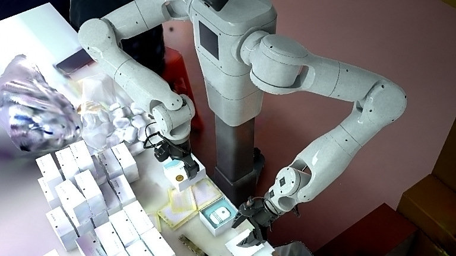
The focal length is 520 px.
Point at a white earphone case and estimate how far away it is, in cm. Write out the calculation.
Position in the image: (225, 214)
Opposite edges: (212, 220), (228, 210)
Size in pixels = √((228 − 212)² + (220 − 210)²) = 19 px
Real size ≈ 5.8 cm
Depth = focal length × real size / size in pixels = 520 × 5.8 / 19 = 158.7 cm
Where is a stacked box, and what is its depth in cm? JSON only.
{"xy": [137, 214], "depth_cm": 142.7}
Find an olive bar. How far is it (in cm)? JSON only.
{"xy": [201, 253], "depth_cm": 152.9}
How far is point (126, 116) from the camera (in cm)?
191.8
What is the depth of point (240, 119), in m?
1.56
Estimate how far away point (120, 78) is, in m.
1.43
